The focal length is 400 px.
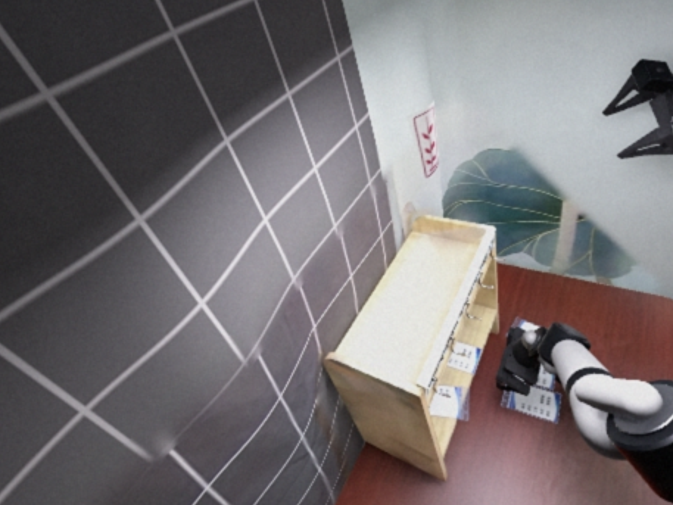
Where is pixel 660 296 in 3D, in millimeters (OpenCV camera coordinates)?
(839, 114, 976)

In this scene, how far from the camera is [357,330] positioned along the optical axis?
786 mm

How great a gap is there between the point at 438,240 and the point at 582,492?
0.551 meters

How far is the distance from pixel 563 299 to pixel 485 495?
0.535 m

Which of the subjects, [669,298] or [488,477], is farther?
[669,298]

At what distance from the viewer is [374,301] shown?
0.826m

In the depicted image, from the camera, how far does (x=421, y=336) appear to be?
73.5 cm

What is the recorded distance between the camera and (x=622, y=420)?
372mm

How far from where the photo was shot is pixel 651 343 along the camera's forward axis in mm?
904

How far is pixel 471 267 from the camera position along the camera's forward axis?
29.22 inches

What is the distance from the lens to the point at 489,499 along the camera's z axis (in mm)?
800

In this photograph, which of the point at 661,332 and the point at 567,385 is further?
the point at 661,332

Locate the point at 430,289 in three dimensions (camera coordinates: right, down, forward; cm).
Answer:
(19.7, 7.3, 80.6)

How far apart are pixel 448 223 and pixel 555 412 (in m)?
0.475

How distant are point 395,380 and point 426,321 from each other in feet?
0.521

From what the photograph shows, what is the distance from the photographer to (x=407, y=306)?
792mm

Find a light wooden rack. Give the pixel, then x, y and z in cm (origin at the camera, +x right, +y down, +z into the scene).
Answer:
[460, 304], at (22.1, 8.9, 69.3)

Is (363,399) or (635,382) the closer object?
(635,382)
